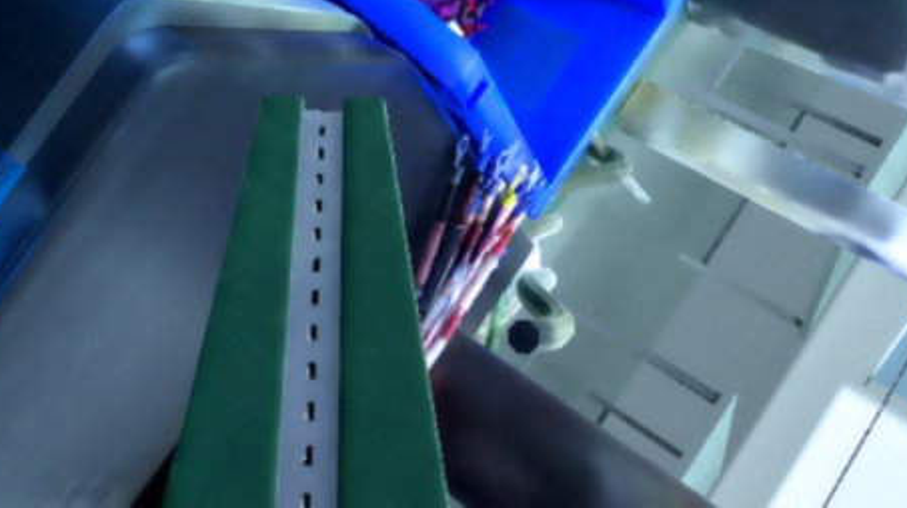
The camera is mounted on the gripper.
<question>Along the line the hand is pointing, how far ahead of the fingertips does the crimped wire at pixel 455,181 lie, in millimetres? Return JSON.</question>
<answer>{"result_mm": 182}</answer>
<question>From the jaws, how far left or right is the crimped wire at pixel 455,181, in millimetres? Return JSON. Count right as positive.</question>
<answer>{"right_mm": 40}</answer>
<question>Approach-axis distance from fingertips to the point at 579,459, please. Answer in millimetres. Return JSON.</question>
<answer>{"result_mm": 126}</answer>
